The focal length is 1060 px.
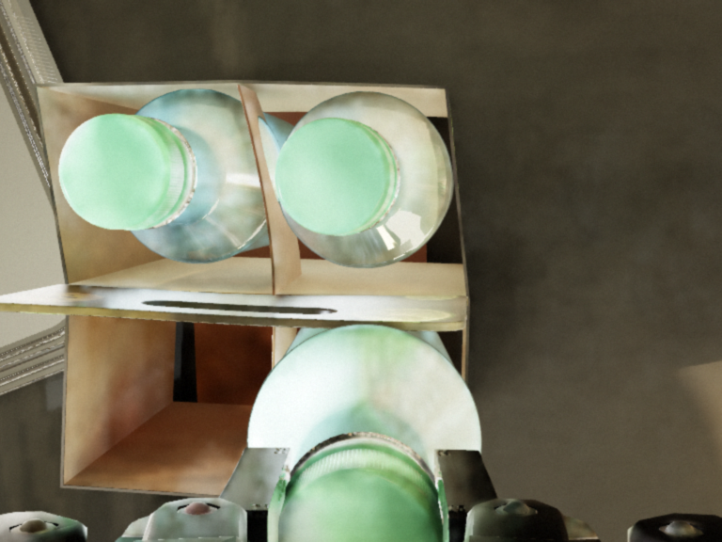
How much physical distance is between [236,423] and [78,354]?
3.35 inches

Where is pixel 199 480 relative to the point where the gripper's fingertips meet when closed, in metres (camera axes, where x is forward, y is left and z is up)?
(0.128, 0.046, -0.020)

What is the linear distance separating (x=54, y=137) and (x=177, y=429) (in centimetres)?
11.4

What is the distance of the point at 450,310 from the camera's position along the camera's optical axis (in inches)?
9.62

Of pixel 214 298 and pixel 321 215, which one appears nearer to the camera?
pixel 321 215

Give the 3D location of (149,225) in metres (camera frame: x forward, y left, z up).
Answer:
(0.240, 0.048, 0.010)

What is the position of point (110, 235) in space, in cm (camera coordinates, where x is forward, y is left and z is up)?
(32.7, 7.7, 1.1)

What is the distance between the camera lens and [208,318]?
0.23 meters

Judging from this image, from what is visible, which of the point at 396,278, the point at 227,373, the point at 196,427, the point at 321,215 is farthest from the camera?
the point at 227,373

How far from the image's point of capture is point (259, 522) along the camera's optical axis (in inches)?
5.32

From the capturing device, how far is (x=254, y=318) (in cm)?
22.7

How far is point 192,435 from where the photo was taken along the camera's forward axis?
35.2cm

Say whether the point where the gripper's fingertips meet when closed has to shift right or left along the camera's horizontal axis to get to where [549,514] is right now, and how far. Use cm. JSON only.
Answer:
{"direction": "right", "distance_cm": 2.2}

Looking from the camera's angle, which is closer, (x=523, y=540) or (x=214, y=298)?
(x=523, y=540)

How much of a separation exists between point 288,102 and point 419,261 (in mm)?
82

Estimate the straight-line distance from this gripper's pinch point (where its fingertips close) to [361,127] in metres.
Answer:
0.09

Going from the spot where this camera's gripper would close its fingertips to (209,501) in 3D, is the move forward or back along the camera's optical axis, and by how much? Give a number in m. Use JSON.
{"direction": "back", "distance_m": 0.041}

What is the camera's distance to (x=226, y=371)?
399 millimetres

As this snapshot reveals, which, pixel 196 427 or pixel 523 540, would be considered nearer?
pixel 523 540

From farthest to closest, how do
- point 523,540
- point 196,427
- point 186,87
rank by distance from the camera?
point 196,427, point 186,87, point 523,540

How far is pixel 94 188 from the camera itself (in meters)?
0.23

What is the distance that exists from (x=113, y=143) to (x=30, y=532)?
12.2 cm

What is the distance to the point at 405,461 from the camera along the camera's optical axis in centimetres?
16.1

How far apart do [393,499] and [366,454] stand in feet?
0.03

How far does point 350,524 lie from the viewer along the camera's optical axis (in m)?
0.15

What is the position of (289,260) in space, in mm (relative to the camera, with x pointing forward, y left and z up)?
(302, 20, 3)
